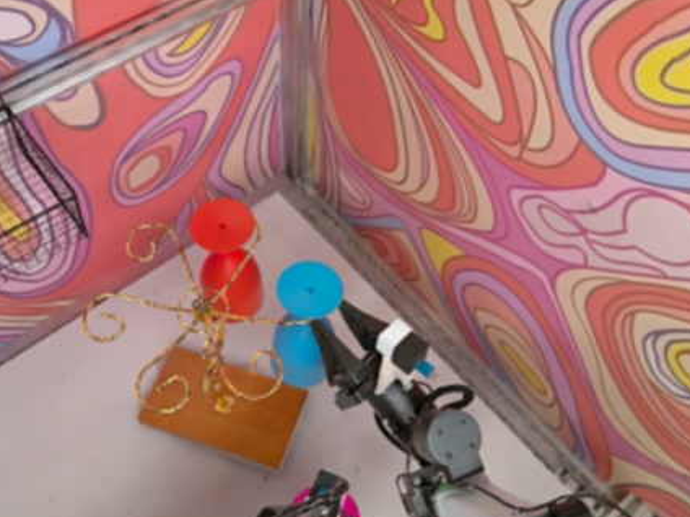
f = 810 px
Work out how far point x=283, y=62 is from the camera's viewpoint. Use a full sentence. The distance between the lens and point x=283, y=62 is 119.6 centimetres.
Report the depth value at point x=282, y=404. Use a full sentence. The depth of point x=282, y=404 is 115.6 centimetres.
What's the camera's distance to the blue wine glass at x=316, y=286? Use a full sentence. The camera sees the blue wine glass at x=316, y=286 at a depth of 90.6 centimetres.
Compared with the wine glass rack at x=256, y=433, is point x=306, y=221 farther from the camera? Yes.
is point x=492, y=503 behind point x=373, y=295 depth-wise No.
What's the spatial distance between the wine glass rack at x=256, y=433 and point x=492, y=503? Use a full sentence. Measured point to point, the wine glass rack at x=256, y=433 and point x=492, y=503 are 43.6 centimetres apart.
